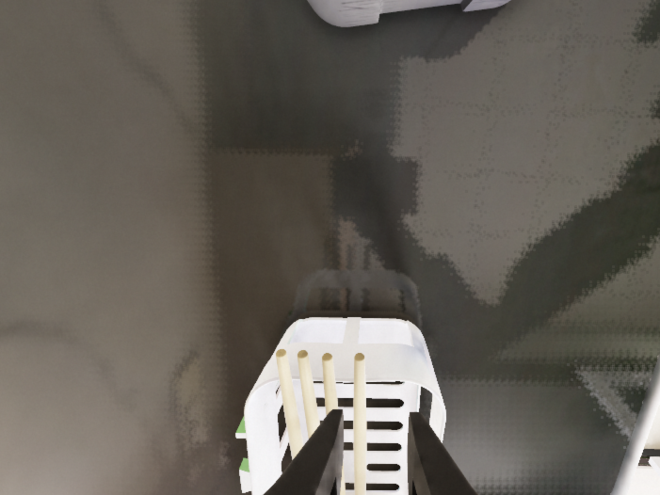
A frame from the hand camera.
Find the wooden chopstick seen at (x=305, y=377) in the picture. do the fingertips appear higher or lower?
The fingertips are lower in the picture.

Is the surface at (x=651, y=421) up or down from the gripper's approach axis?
Move down.

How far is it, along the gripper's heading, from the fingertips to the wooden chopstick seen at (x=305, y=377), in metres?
It's 0.059 m.

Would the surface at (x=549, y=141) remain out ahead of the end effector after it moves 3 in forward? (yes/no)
Yes.

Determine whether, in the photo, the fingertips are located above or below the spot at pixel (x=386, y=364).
The fingertips appear below the spot at pixel (x=386, y=364) in the photo.

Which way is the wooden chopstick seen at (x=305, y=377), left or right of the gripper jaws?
Left, judging by the image.

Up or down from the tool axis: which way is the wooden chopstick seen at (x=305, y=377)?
It's down.

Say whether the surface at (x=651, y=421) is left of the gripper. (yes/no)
No.

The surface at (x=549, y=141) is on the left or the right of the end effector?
From what I can see, right.

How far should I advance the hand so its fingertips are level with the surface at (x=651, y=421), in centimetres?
That'd be 14.0 cm.

